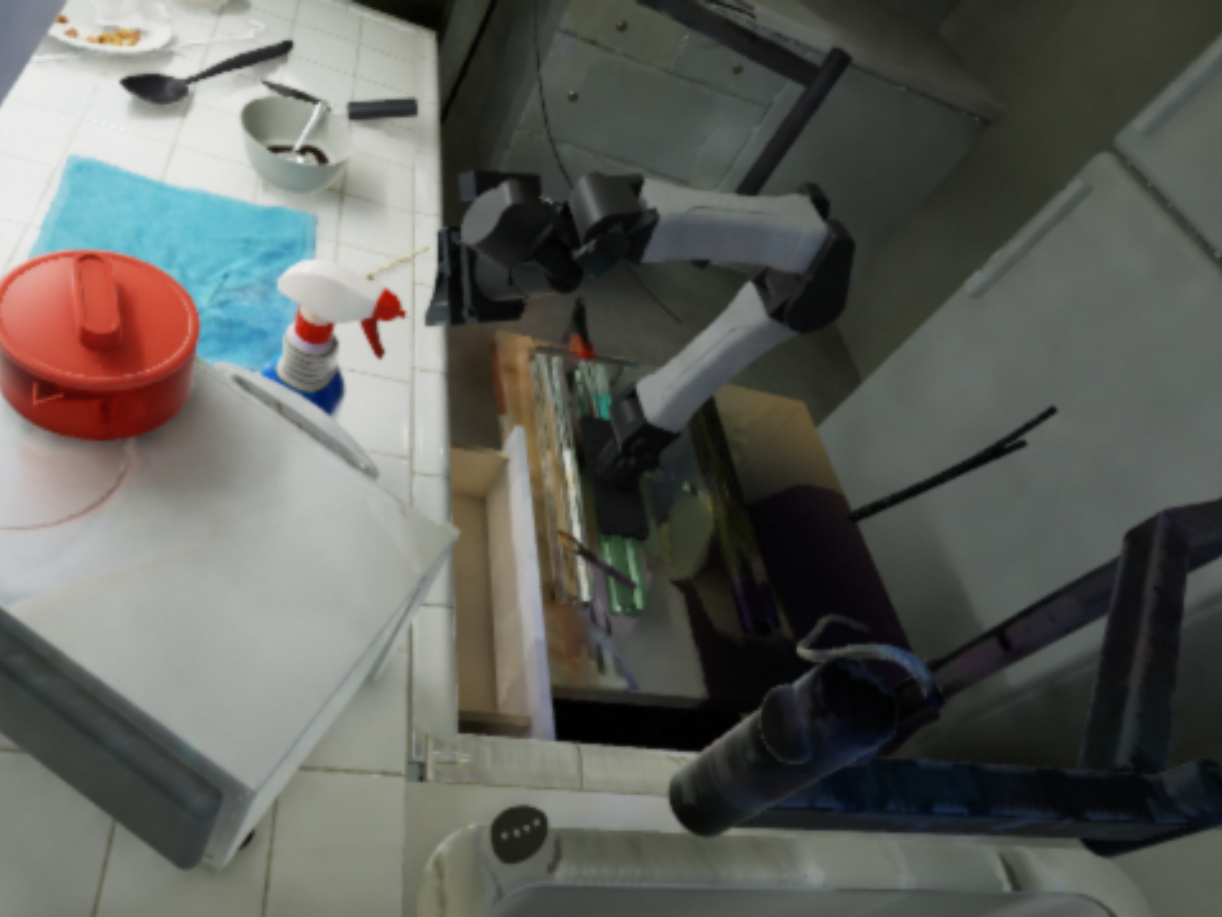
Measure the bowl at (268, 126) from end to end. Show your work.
Real size: about 14.3 cm
Edge pixels: (239, 118), (340, 169)
Size in the image = sqrt((340 - 239)^2 + (169 - 118)^2) = 113 px
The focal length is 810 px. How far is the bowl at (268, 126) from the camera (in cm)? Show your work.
Depth = focal length * real size / size in the image = 810 * 14.3 / 113 = 102.5 cm
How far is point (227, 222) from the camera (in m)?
0.99
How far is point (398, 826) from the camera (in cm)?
64.4
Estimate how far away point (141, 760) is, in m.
0.45
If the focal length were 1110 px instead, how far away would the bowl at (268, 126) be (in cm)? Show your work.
Depth = focal length * real size / size in the image = 1110 * 14.3 / 113 = 140.5 cm
